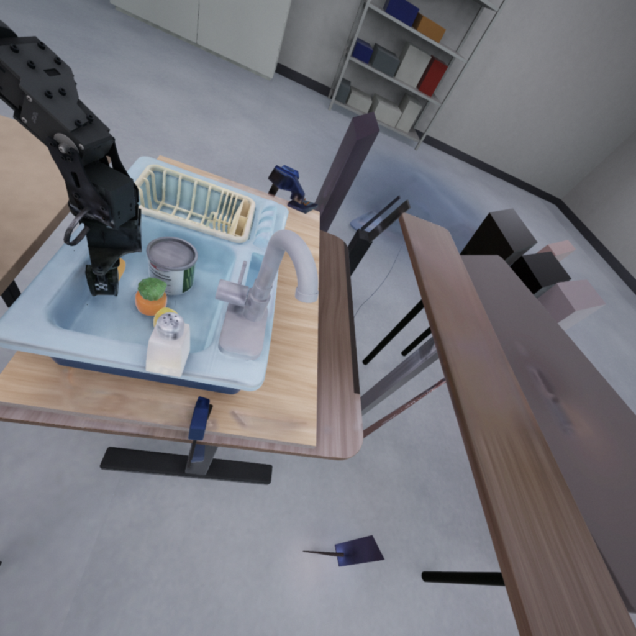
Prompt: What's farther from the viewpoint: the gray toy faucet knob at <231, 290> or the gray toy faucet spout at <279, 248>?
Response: The gray toy faucet knob.

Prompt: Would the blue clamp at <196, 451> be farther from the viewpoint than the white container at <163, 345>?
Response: Yep.

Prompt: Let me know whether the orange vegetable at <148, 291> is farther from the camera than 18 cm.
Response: Yep.

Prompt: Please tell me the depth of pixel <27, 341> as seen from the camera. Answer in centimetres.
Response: 29.8 cm.

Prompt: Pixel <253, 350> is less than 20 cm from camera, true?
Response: Nope.

